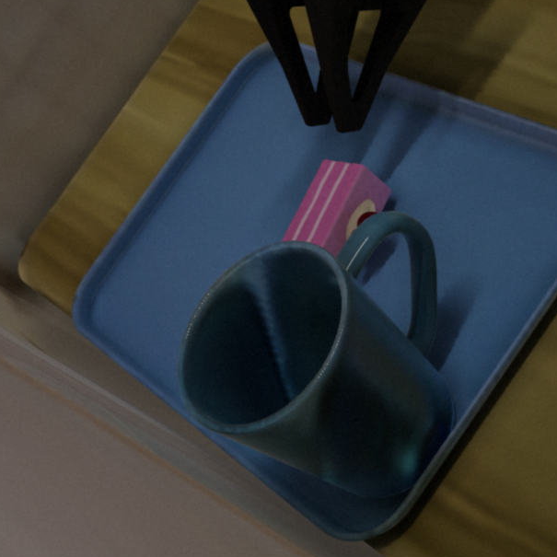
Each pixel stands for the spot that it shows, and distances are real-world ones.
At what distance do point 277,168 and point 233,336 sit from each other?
187mm

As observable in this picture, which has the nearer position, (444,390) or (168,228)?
(444,390)

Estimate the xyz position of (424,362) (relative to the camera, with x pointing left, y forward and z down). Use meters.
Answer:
(-0.063, 0.540, 0.036)

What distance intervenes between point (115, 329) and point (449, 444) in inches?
10.22

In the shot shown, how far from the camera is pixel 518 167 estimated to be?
23.61 inches

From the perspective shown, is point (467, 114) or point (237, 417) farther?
point (467, 114)

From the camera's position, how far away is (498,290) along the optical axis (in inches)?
22.49

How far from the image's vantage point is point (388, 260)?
62.2cm

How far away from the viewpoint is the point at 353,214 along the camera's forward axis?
0.62 meters

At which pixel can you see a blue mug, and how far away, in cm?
[278, 384], 56.3 cm

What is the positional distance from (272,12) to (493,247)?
0.504 ft

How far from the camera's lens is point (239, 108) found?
759 millimetres

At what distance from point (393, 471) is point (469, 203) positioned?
0.15m

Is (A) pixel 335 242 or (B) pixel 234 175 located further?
(B) pixel 234 175

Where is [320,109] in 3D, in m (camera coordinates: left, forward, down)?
(-0.021, 0.629, -0.085)

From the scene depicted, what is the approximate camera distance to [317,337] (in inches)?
22.25

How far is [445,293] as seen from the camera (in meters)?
0.59

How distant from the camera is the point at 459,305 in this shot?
1.906 feet
